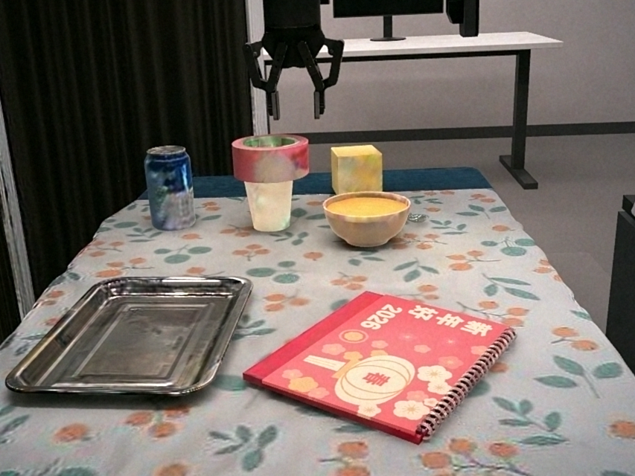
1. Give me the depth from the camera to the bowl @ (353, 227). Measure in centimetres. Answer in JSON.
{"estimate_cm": 93.4}
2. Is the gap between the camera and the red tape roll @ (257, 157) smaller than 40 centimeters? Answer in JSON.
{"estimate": false}
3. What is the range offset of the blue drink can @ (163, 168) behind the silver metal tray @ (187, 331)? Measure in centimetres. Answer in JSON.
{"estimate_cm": 28.3}
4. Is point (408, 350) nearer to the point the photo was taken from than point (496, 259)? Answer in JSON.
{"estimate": true}
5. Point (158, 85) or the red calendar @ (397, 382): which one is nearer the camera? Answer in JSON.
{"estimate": "red calendar @ (397, 382)"}
